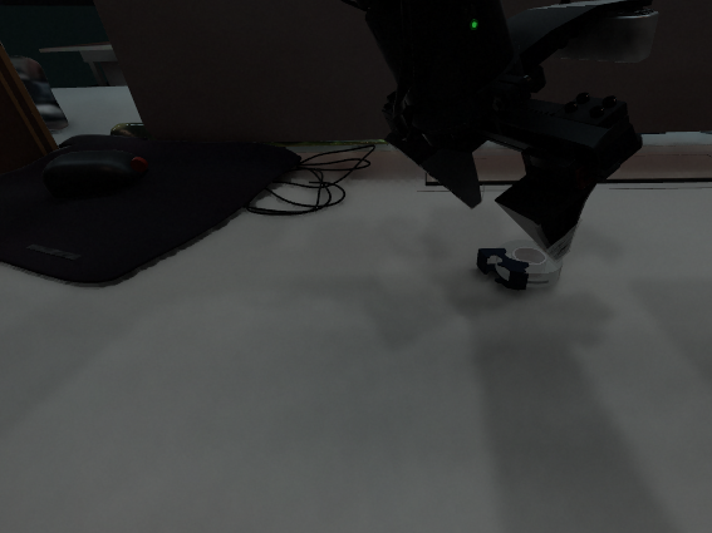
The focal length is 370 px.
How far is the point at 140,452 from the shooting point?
0.205m

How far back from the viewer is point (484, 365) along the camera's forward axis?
0.708ft

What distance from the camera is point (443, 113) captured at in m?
0.167

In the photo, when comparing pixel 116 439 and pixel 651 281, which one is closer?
pixel 116 439

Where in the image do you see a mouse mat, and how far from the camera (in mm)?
[185,189], 455 mm

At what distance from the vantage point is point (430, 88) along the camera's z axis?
16.2 cm

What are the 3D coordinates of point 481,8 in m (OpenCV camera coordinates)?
(0.052, -0.105, 0.141)

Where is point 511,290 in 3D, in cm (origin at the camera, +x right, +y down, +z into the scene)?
(11.9, 1.7, 26.6)

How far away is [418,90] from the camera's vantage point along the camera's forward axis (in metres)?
0.167

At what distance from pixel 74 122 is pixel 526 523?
3.515ft

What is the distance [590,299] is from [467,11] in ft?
0.679

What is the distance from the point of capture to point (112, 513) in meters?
0.183

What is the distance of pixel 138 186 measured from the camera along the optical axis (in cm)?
47.6

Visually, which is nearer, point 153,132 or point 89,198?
point 89,198

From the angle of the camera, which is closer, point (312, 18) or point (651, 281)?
point (651, 281)

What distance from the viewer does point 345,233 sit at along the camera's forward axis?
361 millimetres

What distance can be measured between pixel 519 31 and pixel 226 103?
1.555ft

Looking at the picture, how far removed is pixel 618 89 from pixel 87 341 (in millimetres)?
621
